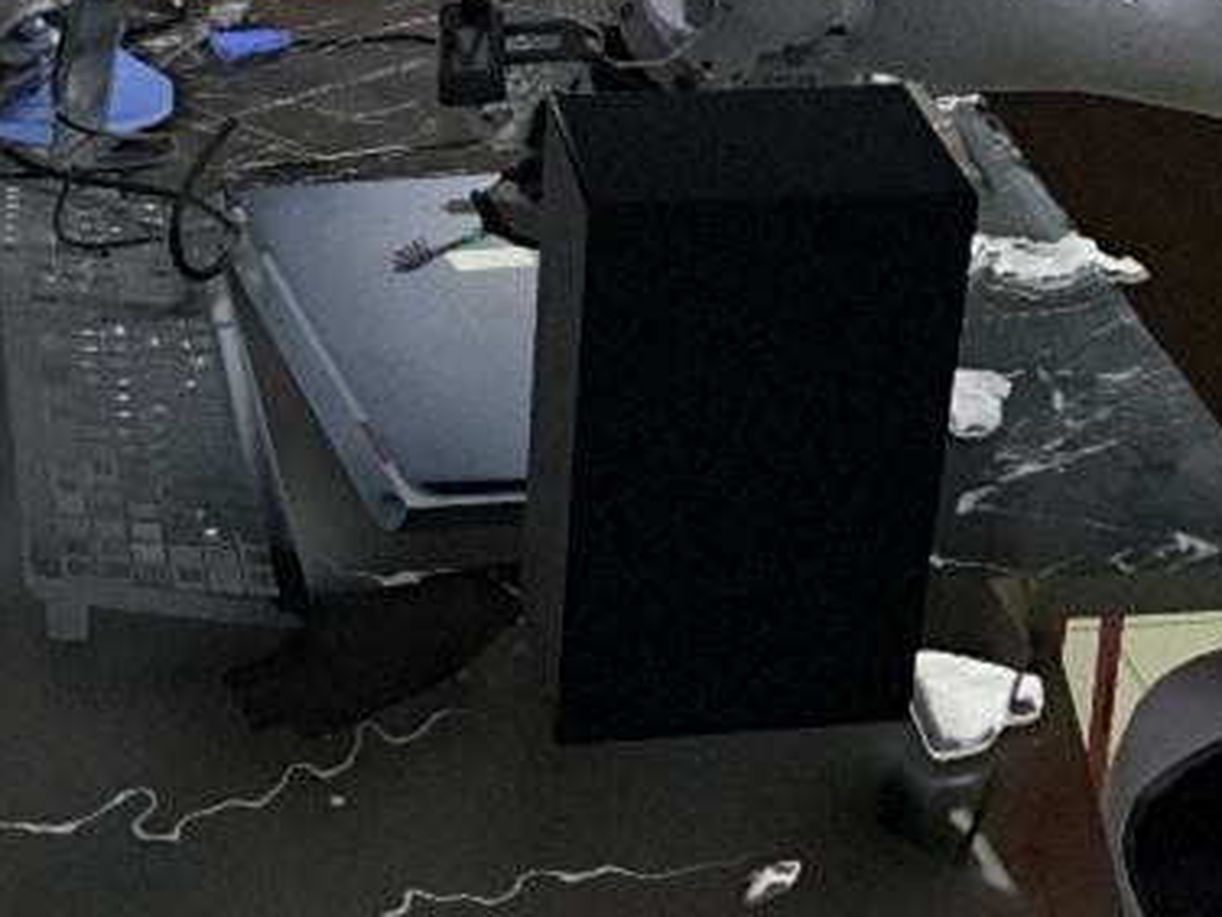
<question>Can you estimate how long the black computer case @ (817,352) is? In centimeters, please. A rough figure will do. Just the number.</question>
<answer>32</answer>
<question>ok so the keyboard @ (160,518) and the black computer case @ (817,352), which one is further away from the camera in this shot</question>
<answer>keyboard</answer>
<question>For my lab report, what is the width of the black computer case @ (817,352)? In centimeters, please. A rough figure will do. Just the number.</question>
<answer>20</answer>
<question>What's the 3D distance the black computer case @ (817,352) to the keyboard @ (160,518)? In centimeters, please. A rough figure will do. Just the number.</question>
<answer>39</answer>
